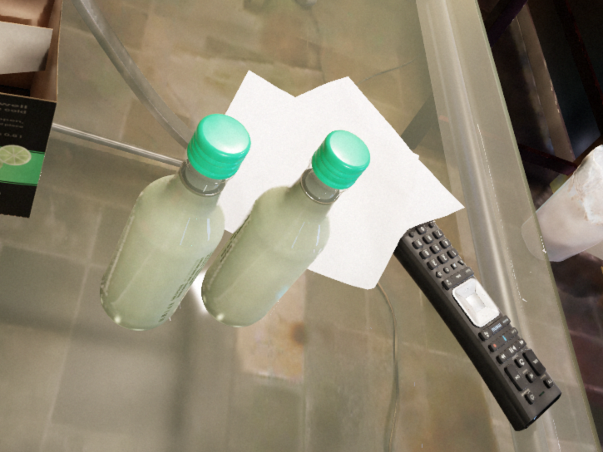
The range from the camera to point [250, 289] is 385 mm.
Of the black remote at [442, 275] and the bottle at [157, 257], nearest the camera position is the bottle.
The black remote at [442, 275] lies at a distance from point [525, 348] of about 85 mm.
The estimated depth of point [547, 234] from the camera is 1783 mm.
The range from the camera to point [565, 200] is 1722 mm.
